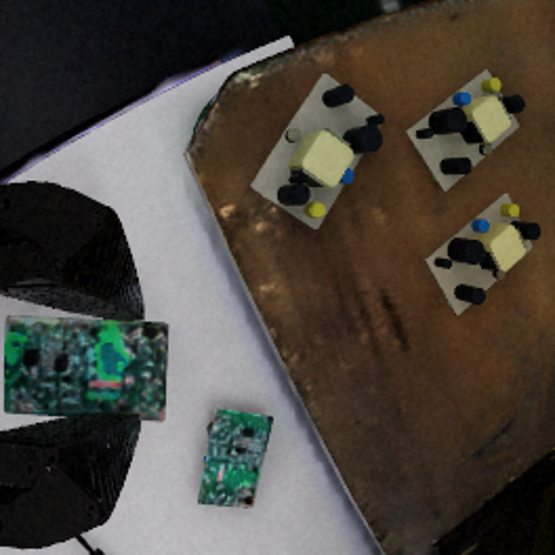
Estimate depth: the green circuit board at (x=91, y=379). A rough figure will do.
About 19 cm
Estimate depth: point (x=518, y=173). A rough figure will do.
About 28 cm
Estimate depth: point (x=57, y=514). A rough figure will do.
About 13 cm
Estimate depth: point (x=404, y=154). A rough figure will do.
About 25 cm
Estimate depth: point (x=101, y=471). A rough figure will do.
About 15 cm
Estimate depth: point (x=202, y=291). A rough figure will do.
About 32 cm
